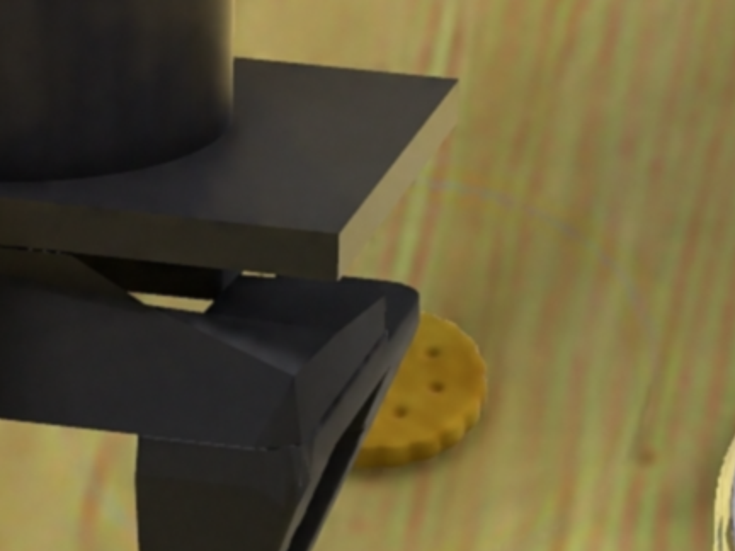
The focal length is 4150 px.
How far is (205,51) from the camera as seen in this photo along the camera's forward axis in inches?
19.65

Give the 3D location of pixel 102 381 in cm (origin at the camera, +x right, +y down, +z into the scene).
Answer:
(-3.1, 1.3, 48.9)

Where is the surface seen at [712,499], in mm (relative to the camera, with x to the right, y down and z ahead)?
(55, 36, 659)

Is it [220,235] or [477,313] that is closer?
[220,235]

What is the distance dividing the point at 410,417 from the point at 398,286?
125 millimetres

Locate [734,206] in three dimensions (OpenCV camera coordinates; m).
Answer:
(0.063, -0.012, 0.711)

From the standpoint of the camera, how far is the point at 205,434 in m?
0.487

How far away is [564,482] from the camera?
26.16 inches

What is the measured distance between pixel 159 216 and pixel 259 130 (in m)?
0.035

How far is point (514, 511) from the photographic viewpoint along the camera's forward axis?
66.0 cm

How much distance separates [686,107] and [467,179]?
0.138 ft

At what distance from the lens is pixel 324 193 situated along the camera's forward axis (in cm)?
48.8

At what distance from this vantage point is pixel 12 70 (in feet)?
1.587

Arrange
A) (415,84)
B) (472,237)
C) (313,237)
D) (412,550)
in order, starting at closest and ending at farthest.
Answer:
1. (313,237)
2. (415,84)
3. (412,550)
4. (472,237)

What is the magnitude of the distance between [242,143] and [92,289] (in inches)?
1.18

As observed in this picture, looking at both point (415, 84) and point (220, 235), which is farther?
point (415, 84)

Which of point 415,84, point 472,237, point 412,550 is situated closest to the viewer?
point 415,84

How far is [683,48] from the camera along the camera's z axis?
2.439 ft

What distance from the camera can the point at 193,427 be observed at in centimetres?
48.7

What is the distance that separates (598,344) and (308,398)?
0.204 metres

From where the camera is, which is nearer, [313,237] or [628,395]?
[313,237]

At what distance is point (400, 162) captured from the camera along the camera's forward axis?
504 mm
